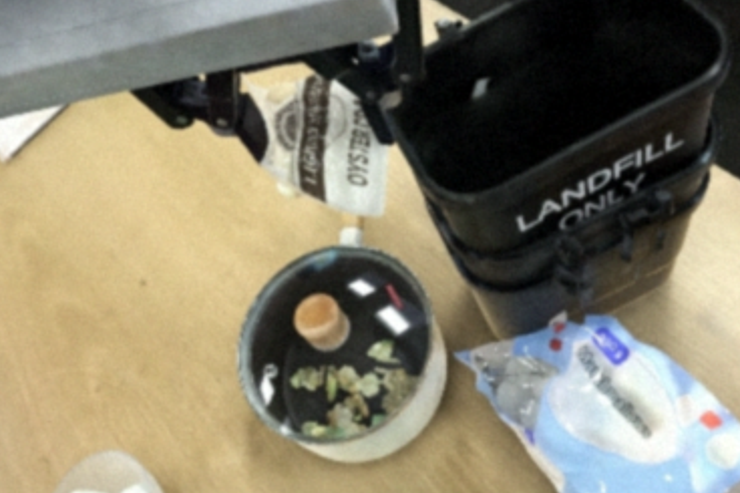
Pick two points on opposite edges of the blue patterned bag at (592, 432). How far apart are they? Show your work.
Real size ≈ 12.8 cm
Edge pixels: (549, 477), (668, 356)
Size in the image = √((668 − 549)² + (477 − 356)²) = 170 px
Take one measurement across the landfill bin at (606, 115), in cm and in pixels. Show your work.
Real size ≈ 19.3 cm
Edge pixels: (412, 172), (713, 14)
Size in the image = √((713 − 412)² + (172 − 14)²) = 340 px
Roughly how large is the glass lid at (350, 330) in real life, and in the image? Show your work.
Real size ≈ 16.8 cm
Edge pixels: (261, 420), (412, 269)
Size in the image = √((412 − 261)² + (420 − 269)²) = 214 px
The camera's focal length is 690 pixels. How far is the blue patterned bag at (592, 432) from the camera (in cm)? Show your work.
Depth = focal length × real size ÷ size in the image = 690 × 12.8 ÷ 170 = 52.0 cm
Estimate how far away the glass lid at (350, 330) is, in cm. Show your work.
Depth = focal length × real size ÷ size in the image = 690 × 16.8 ÷ 214 = 54.2 cm
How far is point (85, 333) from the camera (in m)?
0.735
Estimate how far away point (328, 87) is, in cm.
35.7
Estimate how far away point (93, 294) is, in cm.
76.0
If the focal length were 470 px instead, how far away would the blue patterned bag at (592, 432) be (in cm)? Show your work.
Depth = focal length × real size ÷ size in the image = 470 × 12.8 ÷ 170 = 35.4 cm
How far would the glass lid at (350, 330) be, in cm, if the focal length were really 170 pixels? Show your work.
Depth = focal length × real size ÷ size in the image = 170 × 16.8 ÷ 214 = 13.3 cm
